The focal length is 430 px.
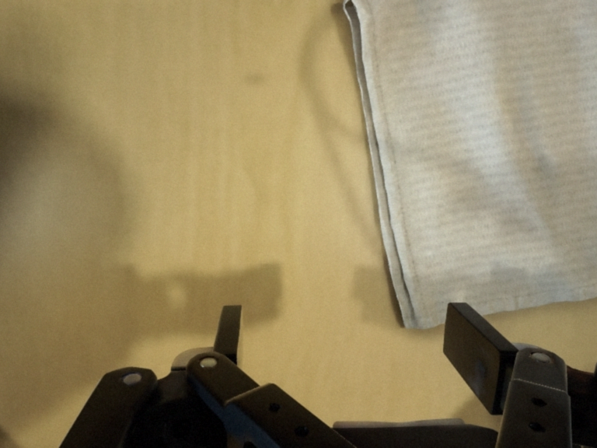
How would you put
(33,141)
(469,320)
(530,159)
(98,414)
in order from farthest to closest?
(530,159), (33,141), (469,320), (98,414)

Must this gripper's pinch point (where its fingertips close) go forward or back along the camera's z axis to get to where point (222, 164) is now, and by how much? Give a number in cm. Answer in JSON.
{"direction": "forward", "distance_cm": 8.9}

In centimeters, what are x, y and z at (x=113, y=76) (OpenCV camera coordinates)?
(-11.1, -8.8, 25.3)

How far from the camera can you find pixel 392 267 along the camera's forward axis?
0.271 m

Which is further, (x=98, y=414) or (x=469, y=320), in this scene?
(x=469, y=320)

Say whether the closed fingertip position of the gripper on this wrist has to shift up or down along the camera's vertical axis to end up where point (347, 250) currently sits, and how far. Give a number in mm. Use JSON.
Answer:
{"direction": "up", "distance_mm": 20}

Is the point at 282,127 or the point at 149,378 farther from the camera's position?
the point at 282,127

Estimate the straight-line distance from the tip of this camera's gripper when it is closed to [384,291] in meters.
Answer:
0.111

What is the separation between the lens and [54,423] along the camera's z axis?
10.26 inches

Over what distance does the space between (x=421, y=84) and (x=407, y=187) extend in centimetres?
6.4

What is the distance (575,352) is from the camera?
0.293 meters

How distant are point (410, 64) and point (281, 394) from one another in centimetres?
22.7

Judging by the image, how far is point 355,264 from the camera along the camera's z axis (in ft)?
0.899

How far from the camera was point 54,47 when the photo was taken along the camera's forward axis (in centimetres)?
24.8

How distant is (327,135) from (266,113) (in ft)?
0.133

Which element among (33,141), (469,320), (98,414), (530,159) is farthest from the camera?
(530,159)

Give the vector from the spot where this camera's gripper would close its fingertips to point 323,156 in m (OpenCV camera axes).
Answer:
(-0.001, -0.080, 0.095)

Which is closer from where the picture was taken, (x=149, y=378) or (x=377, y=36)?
(x=149, y=378)

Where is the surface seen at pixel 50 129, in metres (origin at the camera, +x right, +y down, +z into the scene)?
(-0.148, -0.057, 0.251)

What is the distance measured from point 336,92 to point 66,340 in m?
0.226

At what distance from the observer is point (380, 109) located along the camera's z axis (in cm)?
26.1

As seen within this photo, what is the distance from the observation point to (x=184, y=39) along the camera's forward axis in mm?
256

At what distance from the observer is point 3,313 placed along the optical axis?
254 mm

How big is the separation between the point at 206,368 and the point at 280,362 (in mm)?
171

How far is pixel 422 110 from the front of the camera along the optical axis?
265 mm

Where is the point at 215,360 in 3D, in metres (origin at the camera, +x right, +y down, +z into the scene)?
(-0.022, 0.037, 0.114)

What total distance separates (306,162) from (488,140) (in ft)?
0.368
